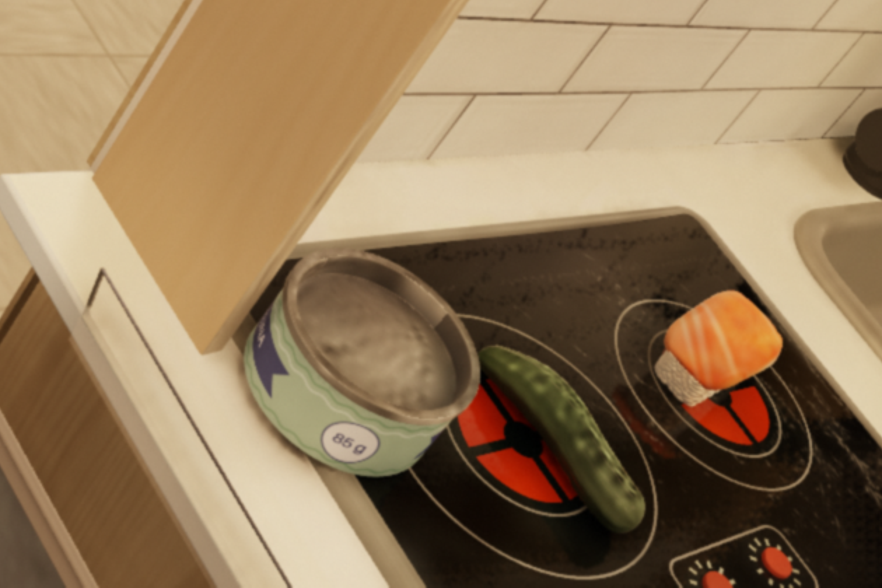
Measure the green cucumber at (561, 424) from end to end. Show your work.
Real size ≈ 7.5 cm
Edges: (501, 346), (638, 524)
Size in pixels = √((638 - 501)² + (524 - 346)²) = 225 px
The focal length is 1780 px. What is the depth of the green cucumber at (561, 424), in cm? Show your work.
Distance from the camera = focal length × real size / size in pixels = 1780 × 7.5 / 225 = 59.3 cm
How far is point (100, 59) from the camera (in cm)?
180.0
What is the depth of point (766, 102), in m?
0.833
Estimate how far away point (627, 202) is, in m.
0.747
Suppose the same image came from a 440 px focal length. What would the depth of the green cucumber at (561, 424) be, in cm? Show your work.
Distance from the camera = focal length × real size / size in pixels = 440 × 7.5 / 225 = 14.7 cm
